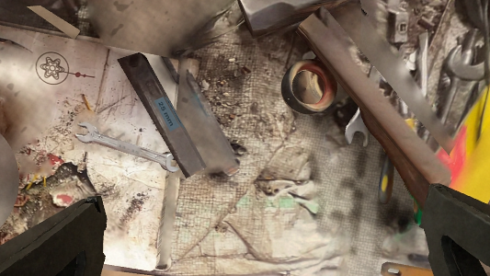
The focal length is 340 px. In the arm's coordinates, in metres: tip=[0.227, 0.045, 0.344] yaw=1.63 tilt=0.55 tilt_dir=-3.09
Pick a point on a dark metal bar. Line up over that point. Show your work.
Dark metal bar: at (175, 136)
Spot straight below the gripper: (255, 145)
Offset right in the picture ~ -0.081 m
Offset up in the picture ~ 0.013 m
Picture right, in the arm's axes = (cos(yaw), sin(yaw)) = (cos(1.63), sin(1.63)) = (-0.059, 0.998)
Picture up, in the arm's axes = (-sin(yaw), cos(yaw)) = (-0.998, -0.059)
Move = offset right * picture right + offset up * picture up = -0.081 * (-0.059, 0.998) + 0.013 * (-0.998, -0.059) = (-0.008, -0.082) m
New position = tip + move = (0.227, 0.045) + (-0.008, -0.082) = (0.219, -0.037) m
Distance to move = sqrt((-0.008)**2 + (-0.082)**2) = 0.082 m
Already lined up (within 0.02 m)? 0.082 >= 0.02, so no
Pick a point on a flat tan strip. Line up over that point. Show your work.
Flat tan strip: at (69, 28)
Spot straight below the gripper: (255, 145)
Offset right in the picture ~ -0.203 m
Offset up in the picture ~ 0.135 m
Picture right, in the arm's axes = (cos(yaw), sin(yaw)) = (cos(1.63), sin(1.63)) = (-0.059, 0.998)
Picture up, in the arm's axes = (-sin(yaw), cos(yaw)) = (-0.998, -0.059)
Move = offset right * picture right + offset up * picture up = -0.203 * (-0.059, 0.998) + 0.135 * (-0.998, -0.059) = (-0.123, -0.211) m
New position = tip + move = (0.227, 0.045) + (-0.123, -0.211) = (0.104, -0.166) m
Distance to move = sqrt((-0.123)**2 + (-0.211)**2) = 0.244 m
Already lined up (within 0.02 m)? 0.244 >= 0.02, so no
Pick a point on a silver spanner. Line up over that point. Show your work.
Silver spanner: at (140, 152)
Spot straight below the gripper: (255, 145)
Offset right in the picture ~ -0.121 m
Offset up in the picture ~ -0.003 m
Picture right, in the arm's axes = (cos(yaw), sin(yaw)) = (cos(1.63), sin(1.63)) = (-0.059, 0.998)
Picture up, in the arm's axes = (-sin(yaw), cos(yaw)) = (-0.998, -0.059)
Move = offset right * picture right + offset up * picture up = -0.121 * (-0.059, 0.998) + (-0.003) * (-0.998, -0.059) = (0.010, -0.121) m
New position = tip + move = (0.227, 0.045) + (0.010, -0.121) = (0.237, -0.076) m
Distance to move = sqrt(0.010**2 + (-0.121)**2) = 0.121 m
Already lined up (within 0.02 m)? 0.121 >= 0.02, so no
